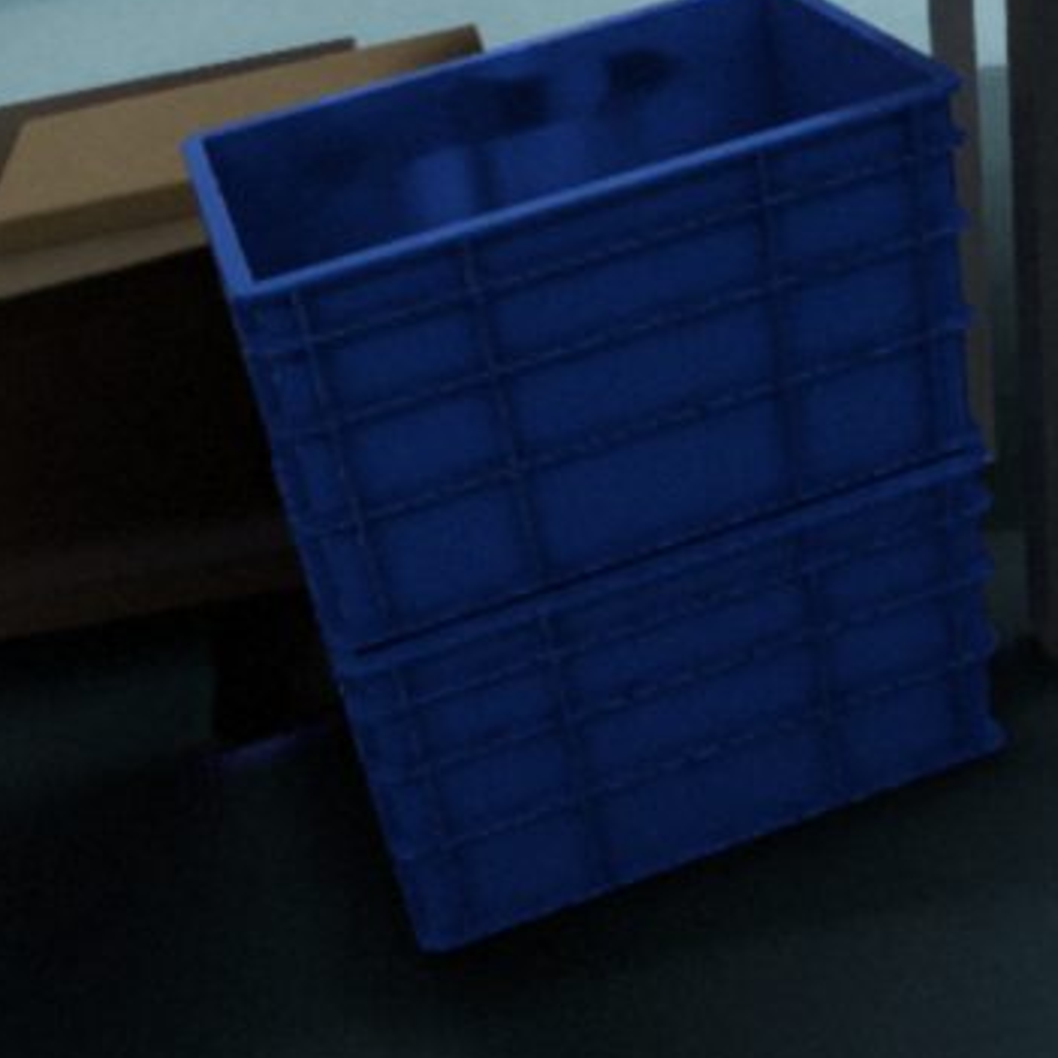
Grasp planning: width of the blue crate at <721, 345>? approx. 48.0 centimeters
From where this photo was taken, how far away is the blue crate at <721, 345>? approx. 109.6 centimeters
